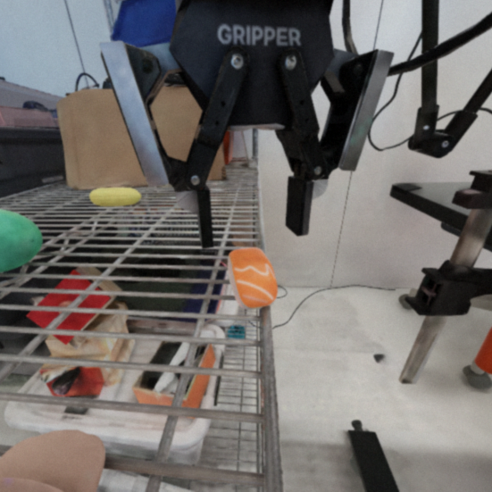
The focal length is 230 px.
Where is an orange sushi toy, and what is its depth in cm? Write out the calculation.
Position in the image: (249, 275)
Opposite edges: (244, 248), (259, 308)
Apparent size = √((259 - 244)² + (308 - 248)²) = 62 px
Real size ≈ 4.6 cm
Depth = focal length · real size / apparent size = 230 · 4.6 / 62 = 17.1 cm
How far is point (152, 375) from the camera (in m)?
0.50
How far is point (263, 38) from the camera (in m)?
0.11
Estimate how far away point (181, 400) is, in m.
0.11
